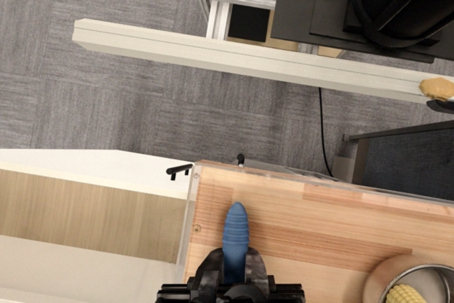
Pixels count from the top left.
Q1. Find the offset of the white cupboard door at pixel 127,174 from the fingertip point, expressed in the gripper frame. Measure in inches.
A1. left: 8 inches, up: 2 inches and forward: 7 inches

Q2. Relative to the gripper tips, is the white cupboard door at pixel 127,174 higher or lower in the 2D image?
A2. higher

